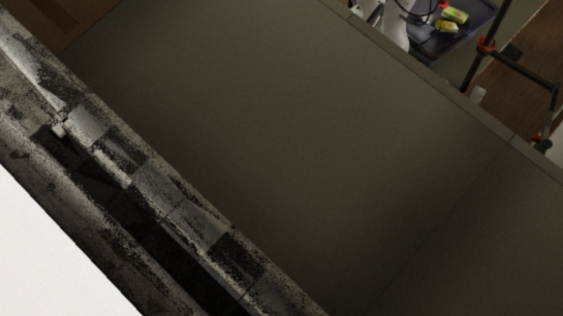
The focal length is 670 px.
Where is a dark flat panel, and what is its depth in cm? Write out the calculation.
Location: (499, 128)
Edge pixels: (350, 16), (510, 138)
Size in pixels = √((510 − 350)² + (138 − 16)²) = 201 px
Physical size ≈ 29.5 cm
Depth = focal length × physical size ÷ size in pixels = 670 × 29.5 ÷ 201 = 98.3 cm
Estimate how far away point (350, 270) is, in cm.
87.4
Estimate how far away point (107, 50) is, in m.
1.022
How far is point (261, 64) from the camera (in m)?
1.004
